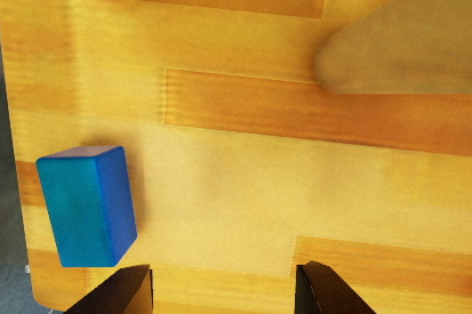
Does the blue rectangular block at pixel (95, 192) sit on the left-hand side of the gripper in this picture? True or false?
True
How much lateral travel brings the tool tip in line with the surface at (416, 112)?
That's 10.0 centimetres right.
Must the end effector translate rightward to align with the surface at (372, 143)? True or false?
True
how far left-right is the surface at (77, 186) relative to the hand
Should be 6.9 centimetres left.
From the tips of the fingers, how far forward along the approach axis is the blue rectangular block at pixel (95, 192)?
2.4 centimetres along the approach axis.
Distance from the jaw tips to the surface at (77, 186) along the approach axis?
Approx. 2.4 centimetres.
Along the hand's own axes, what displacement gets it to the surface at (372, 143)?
It's 8.0 centimetres right, 4.6 centimetres up and 4.8 centimetres forward in the gripper's frame.
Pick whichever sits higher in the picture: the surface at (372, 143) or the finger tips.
In the picture, the surface at (372, 143) appears higher than the finger tips.
